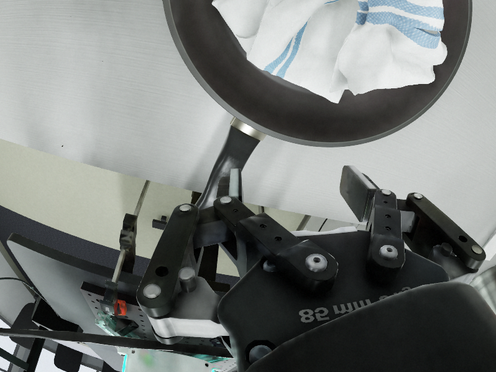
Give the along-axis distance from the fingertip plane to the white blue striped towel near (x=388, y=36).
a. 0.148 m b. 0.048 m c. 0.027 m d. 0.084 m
c

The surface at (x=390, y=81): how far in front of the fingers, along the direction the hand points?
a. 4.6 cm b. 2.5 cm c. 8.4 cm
a

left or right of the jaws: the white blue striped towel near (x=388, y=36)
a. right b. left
a

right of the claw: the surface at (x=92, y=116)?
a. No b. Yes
a

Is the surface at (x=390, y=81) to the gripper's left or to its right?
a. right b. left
a

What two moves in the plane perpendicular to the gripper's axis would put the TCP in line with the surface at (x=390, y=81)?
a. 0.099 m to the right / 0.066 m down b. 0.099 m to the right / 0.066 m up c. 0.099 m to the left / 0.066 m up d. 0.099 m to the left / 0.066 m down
b

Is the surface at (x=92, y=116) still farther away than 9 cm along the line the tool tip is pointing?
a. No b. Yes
b

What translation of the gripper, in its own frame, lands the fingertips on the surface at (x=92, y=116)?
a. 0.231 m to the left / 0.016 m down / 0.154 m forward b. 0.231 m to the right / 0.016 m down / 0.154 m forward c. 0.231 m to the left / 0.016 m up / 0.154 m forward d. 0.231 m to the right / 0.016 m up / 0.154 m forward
c

